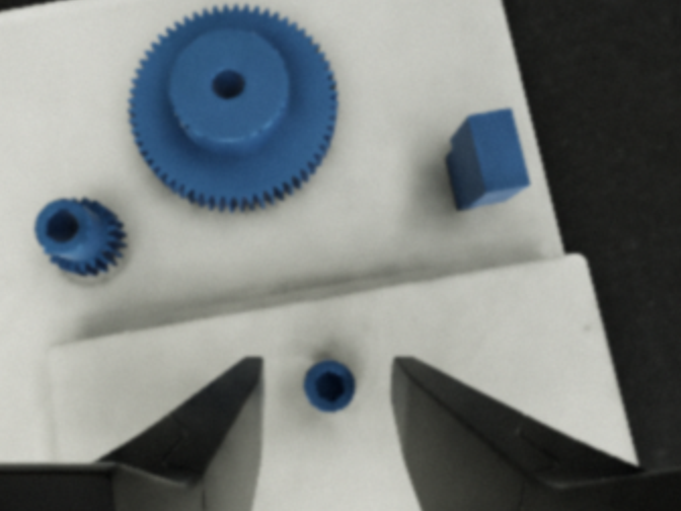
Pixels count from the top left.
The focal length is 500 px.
Where along the depth axis is the surface at column 173, row 380, counting from the camera? I need it in cm. Answer: 13 centimeters.
If you measured from the camera, would the surface at column 248, row 451 or the small blue gear near column 82, row 236 be closer? Answer: The surface at column 248, row 451.
Camera-to-large blue gear near column 205, row 118 range? I need it in cm. Answer: 14 centimeters.
is the camera less than 20 centimeters away from the surface at column 519, row 398 Answer: Yes.
Where along the depth axis is the small blue peg near column 327, row 380, counting from the camera? I need it in cm. Answer: 12 centimeters.
The surface at column 57, row 90 is how far from the camera? I need it in cm. Answer: 15 centimeters.
distance from camera to the surface at column 359, row 220? I need it in cm. Answer: 16 centimeters.
Checking: how far is the surface at column 538, row 157 from my camera right now? I need it in cm. Answer: 17 centimeters.
